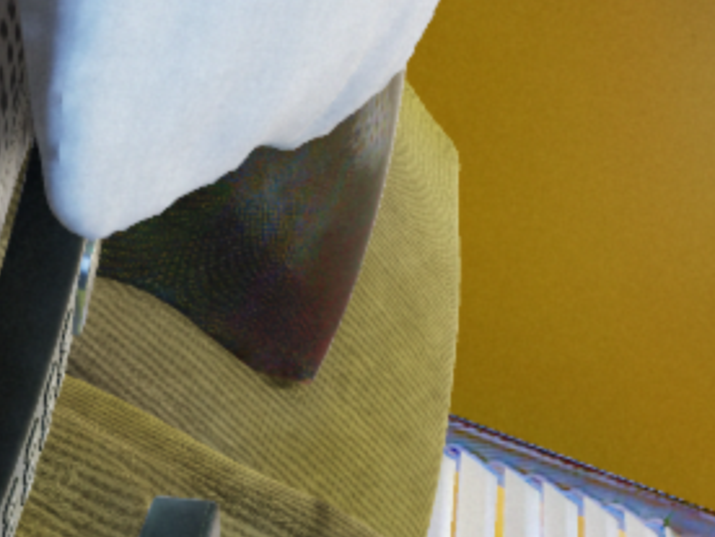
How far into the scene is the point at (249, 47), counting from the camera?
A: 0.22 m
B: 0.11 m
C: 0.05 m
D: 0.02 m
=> A
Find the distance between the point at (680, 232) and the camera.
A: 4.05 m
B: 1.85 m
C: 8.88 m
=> B
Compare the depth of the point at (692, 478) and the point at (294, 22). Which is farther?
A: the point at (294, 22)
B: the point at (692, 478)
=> B
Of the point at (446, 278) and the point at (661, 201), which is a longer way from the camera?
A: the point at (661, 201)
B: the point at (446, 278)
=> A
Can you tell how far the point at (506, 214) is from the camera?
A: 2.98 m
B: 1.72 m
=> B
